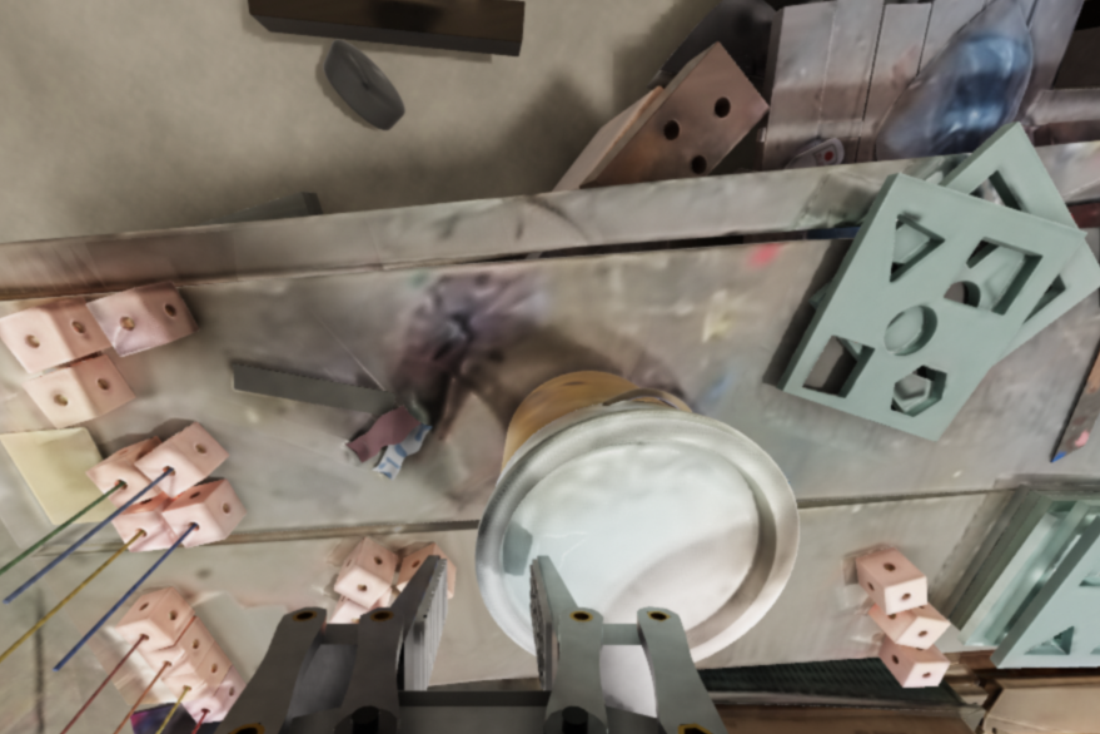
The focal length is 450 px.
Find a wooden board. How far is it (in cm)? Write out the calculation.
Location: (671, 124)
Opposite edges: (645, 111), (709, 172)
Apparent size = sqrt((709 - 645)^2 + (172 - 111)^2) = 88 px
Physical size: about 9.8 cm
Depth = focal length * physical size / apparent size = 450 * 9.8 / 88 = 50.1 cm
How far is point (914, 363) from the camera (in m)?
0.269
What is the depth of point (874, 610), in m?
0.371
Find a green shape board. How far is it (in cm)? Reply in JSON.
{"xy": [955, 222], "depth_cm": 23.6}
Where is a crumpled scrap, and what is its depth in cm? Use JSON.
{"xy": [402, 439], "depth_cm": 28.6}
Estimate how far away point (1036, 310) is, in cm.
26.6
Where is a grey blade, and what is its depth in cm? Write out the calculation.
Location: (280, 388)
Opposite edges: (234, 376), (394, 405)
Apparent size = sqrt((394 - 234)^2 + (405 - 376)^2) = 163 px
Physical size: about 9.8 cm
Depth = focal length * physical size / apparent size = 450 * 9.8 / 163 = 27.1 cm
